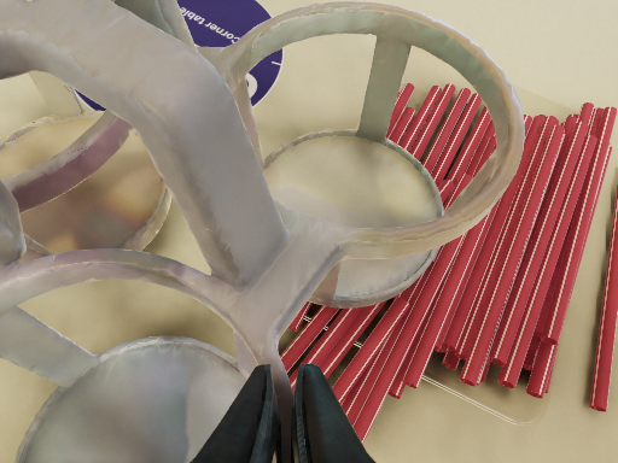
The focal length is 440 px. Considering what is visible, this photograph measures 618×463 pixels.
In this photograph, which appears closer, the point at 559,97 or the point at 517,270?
the point at 517,270

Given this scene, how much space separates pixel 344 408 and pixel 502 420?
0.227 feet

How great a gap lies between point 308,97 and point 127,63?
18.8 centimetres

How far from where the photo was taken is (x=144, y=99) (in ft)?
0.207

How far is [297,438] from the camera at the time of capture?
6.6 centimetres

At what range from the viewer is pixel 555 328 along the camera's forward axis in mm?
177

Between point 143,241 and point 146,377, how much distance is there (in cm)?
5.6

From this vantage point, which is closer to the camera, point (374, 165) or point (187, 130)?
point (187, 130)

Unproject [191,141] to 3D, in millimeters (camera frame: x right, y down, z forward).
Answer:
(-18, -14, 68)

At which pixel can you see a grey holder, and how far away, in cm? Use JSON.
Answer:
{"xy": [76, 160], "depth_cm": 12.4}

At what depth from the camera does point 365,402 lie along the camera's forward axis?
0.539 feet

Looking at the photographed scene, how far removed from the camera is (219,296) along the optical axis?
10.4 cm

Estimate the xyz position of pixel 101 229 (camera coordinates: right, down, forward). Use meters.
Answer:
(-0.085, -0.001, 0.183)

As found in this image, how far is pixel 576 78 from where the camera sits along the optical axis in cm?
27.2

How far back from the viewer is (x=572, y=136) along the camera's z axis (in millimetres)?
221

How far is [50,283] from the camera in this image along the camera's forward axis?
111 millimetres

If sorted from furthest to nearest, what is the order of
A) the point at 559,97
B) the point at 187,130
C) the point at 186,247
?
the point at 559,97 > the point at 186,247 > the point at 187,130

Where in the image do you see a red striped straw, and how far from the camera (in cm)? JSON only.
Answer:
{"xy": [503, 276], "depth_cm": 18.3}

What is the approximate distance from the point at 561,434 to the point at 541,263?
0.071 metres
